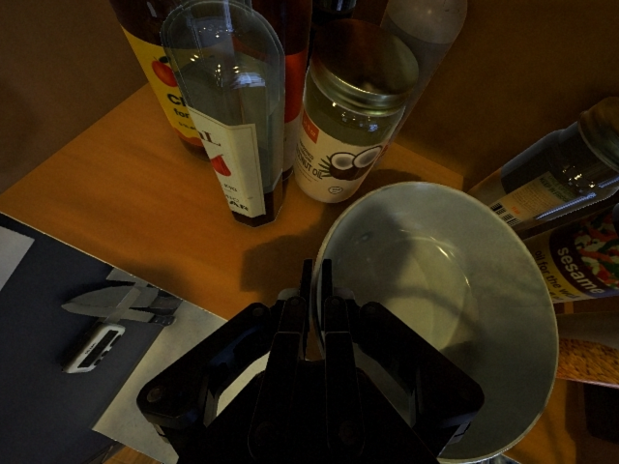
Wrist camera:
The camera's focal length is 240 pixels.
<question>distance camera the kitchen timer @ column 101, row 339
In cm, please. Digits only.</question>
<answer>42.9</answer>
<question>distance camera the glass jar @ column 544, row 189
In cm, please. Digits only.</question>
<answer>18.9</answer>
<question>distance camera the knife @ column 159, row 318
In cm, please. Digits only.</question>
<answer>60.2</answer>
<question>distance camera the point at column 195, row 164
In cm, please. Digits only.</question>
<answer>26.0</answer>
